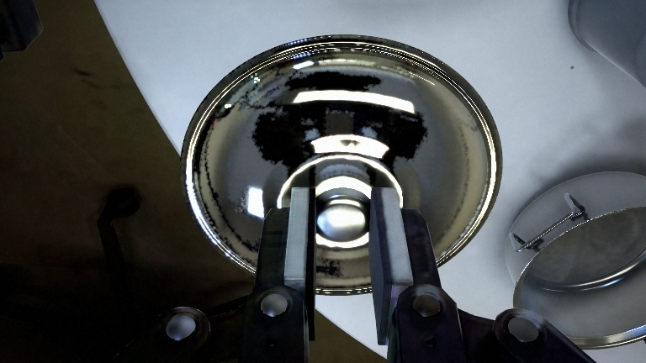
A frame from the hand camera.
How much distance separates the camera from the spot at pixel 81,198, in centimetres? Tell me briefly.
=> Relative to the camera, the spot at pixel 81,198 sits at a depth of 119.5 centimetres.
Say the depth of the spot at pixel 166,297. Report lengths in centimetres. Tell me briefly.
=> The range from the camera to the spot at pixel 166,297 is 138.7 centimetres.
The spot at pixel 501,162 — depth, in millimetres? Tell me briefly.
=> The spot at pixel 501,162 lies at roughly 154 millimetres from the camera.
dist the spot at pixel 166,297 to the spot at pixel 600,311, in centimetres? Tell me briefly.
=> The distance from the spot at pixel 166,297 to the spot at pixel 600,311 is 124.2 centimetres.
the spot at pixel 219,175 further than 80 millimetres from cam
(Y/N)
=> Y
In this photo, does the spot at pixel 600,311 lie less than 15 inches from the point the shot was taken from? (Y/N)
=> Y
